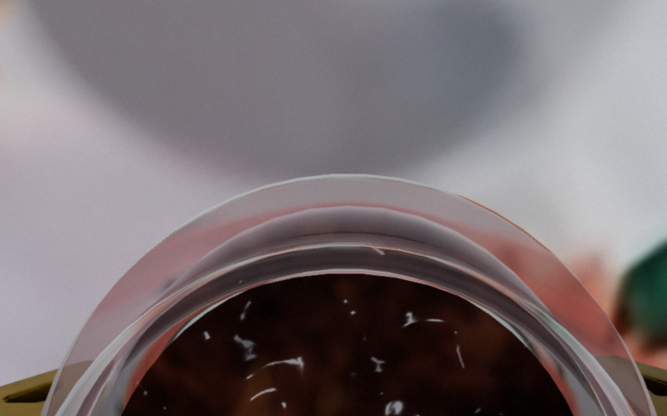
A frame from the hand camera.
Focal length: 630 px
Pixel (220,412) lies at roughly 68 mm from the camera.
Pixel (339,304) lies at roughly 69 mm from the camera.
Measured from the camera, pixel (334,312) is 68 mm away.
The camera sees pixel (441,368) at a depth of 66 mm.
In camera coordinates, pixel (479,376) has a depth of 65 mm.
